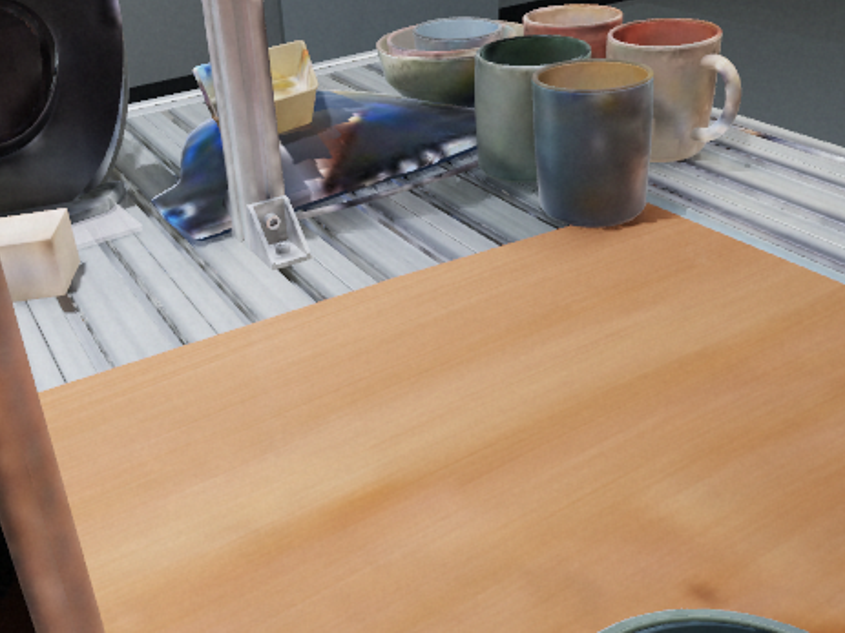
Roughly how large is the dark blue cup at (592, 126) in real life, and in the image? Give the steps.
True size ≈ 11.7 cm
Edge pixels: (592, 58), (592, 227)
Apparent size = 227 - 58 = 169 px
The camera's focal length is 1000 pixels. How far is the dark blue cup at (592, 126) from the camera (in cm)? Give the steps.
Depth = focal length · true size / apparent size = 1000 · 11.7 / 169 = 69.2 cm
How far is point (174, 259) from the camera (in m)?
0.67
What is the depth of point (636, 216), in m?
0.65
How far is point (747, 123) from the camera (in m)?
0.80
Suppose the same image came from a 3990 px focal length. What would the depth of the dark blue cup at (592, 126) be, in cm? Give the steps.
Depth = focal length · true size / apparent size = 3990 · 11.7 / 169 = 276.2 cm
